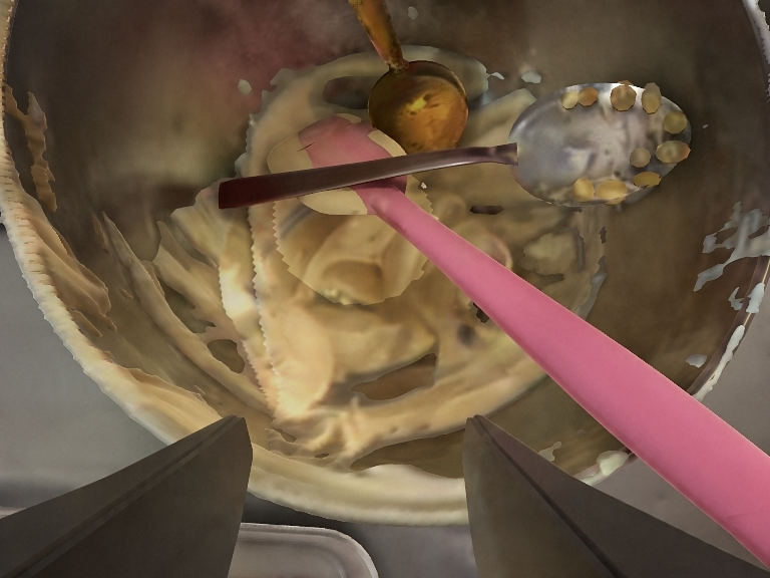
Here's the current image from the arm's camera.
Pick whichever of the pink silicone spatula at 651,421 and the steel spoon at 631,153 is closer to the fingertips. Of the pink silicone spatula at 651,421 and the steel spoon at 631,153, the one with less distance to the fingertips is the pink silicone spatula.
How far to the side of the end effector does pixel 250,70 lie? The left/right gap between the gripper fingers and pixel 250,70 measures 59 mm to the left.
Gripper needs to go left or right to reach pixel 622,278? Pixel 622,278 is positioned to the gripper's right.
how far to pixel 352,172 from the fingertips The distance separating pixel 352,172 from the fingertips is 167 mm.
